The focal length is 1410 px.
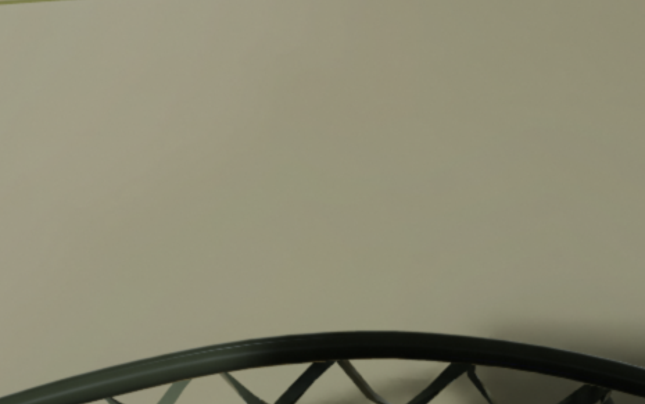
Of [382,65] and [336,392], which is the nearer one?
[336,392]

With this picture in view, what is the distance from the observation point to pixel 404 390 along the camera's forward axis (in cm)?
24.4

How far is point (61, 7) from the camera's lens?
11.30 inches

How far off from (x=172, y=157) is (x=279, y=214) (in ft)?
0.079

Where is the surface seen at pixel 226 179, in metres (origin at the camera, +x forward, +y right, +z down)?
(0.266, -0.018, -0.004)

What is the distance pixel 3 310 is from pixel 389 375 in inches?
2.72

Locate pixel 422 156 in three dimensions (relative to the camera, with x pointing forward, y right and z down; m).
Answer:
(0.269, 0.019, -0.009)

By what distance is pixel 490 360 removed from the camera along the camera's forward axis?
0.434 ft

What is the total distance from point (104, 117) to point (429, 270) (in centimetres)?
7.0

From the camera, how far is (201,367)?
0.132 meters

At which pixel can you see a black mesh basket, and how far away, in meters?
(275, 351), 0.133 meters

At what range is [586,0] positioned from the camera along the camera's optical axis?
0.288 meters

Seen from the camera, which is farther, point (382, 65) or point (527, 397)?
point (382, 65)

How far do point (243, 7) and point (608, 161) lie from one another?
0.080m

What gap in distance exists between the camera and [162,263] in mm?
257

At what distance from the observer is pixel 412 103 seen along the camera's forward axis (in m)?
0.275

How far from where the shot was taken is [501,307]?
25.2 centimetres
